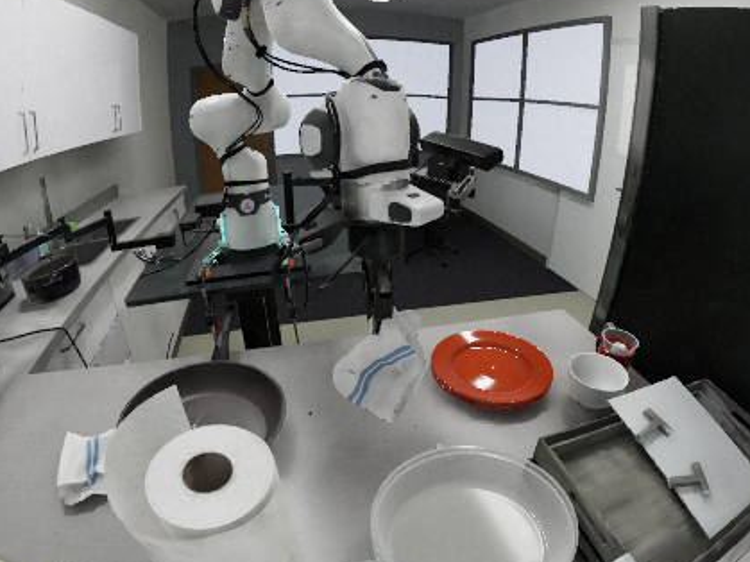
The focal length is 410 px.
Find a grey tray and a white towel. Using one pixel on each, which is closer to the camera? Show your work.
Grey tray: at (629, 466), depth ≈ 54.1 cm
White towel: at (391, 382), depth ≈ 62.2 cm
Depths: 54.1 < 62.2
Answer: grey tray
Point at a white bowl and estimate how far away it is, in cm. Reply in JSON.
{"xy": [605, 378], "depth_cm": 77.5}
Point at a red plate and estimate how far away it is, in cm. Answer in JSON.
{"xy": [514, 374], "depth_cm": 81.2}
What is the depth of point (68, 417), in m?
0.644
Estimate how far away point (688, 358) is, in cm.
74.5
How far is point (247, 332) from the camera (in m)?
1.020
